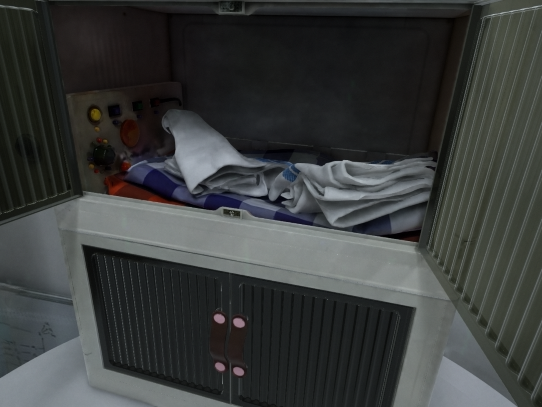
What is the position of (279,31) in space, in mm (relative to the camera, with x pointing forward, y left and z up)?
(563, -13, 269)

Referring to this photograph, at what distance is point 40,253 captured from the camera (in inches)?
37.03

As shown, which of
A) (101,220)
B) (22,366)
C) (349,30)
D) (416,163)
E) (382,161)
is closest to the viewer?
(416,163)

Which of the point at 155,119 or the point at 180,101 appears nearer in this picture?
the point at 155,119

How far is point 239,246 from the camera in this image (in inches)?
15.03

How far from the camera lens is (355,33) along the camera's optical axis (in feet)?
1.759

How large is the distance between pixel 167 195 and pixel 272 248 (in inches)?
6.20

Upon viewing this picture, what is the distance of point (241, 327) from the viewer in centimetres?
41.8

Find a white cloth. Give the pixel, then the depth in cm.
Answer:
(216, 160), 42.0 cm

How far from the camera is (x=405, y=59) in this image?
0.531 meters

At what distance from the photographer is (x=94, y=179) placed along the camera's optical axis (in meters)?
0.451

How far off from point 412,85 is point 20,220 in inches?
37.62

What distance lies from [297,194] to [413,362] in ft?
0.713

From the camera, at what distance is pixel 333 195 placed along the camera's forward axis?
340 millimetres

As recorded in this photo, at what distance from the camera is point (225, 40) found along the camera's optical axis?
1.934 feet

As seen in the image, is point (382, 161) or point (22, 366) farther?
point (22, 366)

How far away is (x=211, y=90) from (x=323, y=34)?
208 mm

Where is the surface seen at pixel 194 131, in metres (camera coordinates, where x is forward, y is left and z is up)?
(0.456, 0.097, 0.091)
